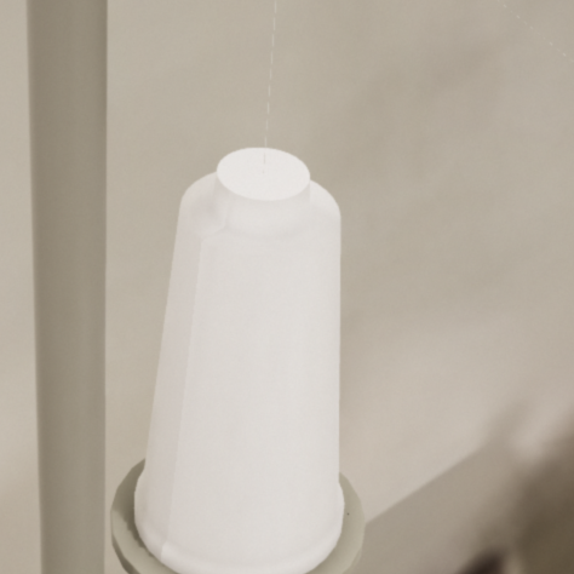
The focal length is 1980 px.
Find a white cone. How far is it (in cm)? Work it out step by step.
Pixel: (271, 372)
Edges: (158, 368), (339, 368)
Size in pixels = 339 - 158 = 181 px
Real size: about 4.9 cm
Depth = focal length * real size / size in pixels = 1980 * 4.9 / 181 = 53.6 cm
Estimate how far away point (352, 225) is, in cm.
94.6
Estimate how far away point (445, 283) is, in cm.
104.3
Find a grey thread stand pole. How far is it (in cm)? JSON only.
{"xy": [81, 191], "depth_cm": 44.6}
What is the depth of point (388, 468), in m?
1.10
